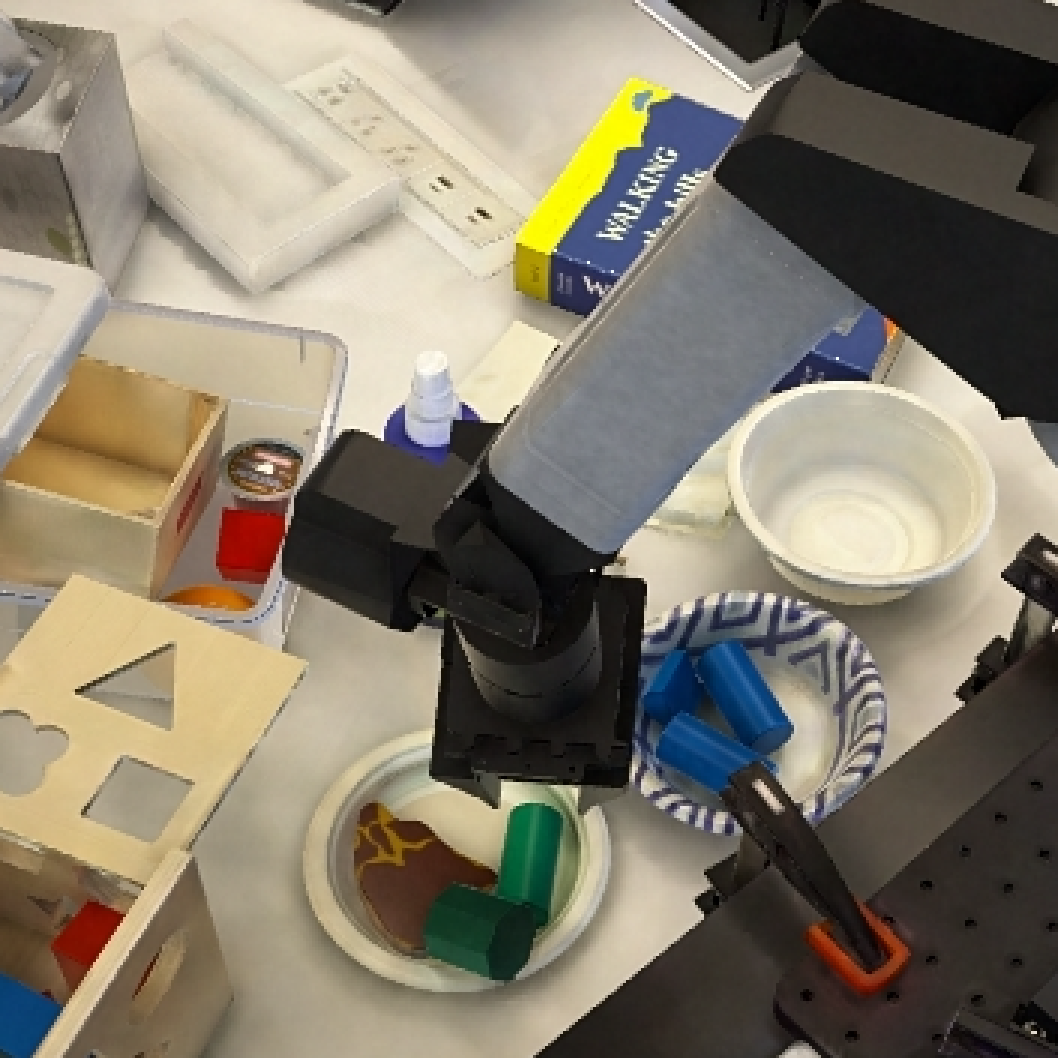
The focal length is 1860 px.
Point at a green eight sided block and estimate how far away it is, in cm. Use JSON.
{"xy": [490, 930], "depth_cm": 88.4}
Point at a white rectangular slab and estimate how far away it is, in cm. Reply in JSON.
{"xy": [196, 148], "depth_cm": 122.4}
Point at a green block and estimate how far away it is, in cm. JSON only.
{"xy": [526, 840], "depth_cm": 94.0}
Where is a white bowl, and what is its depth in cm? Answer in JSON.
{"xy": [921, 511], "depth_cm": 112.1}
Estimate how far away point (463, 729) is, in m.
0.813
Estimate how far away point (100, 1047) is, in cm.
76.7
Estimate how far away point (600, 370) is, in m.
0.584
